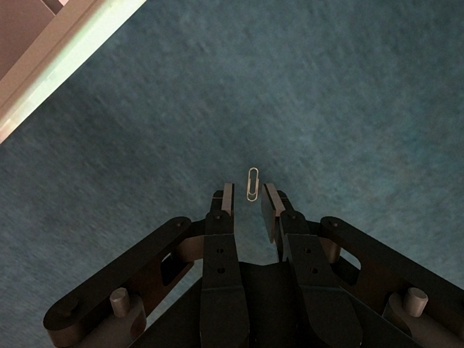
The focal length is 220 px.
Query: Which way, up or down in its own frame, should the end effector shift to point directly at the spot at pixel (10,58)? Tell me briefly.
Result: It's up.
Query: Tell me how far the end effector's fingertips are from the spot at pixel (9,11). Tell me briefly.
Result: 20 centimeters.
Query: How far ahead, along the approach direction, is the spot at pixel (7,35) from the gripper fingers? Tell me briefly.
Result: 4 centimeters ahead.
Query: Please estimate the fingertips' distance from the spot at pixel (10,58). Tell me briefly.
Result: The fingertips are 19 centimeters from the spot at pixel (10,58).
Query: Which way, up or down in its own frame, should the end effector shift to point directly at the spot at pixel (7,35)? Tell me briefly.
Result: It's up.
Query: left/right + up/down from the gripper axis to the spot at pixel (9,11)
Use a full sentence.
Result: The gripper should go 15 centimeters to the left and 12 centimeters up.
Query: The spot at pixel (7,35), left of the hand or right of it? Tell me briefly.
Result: From what I can see, left.
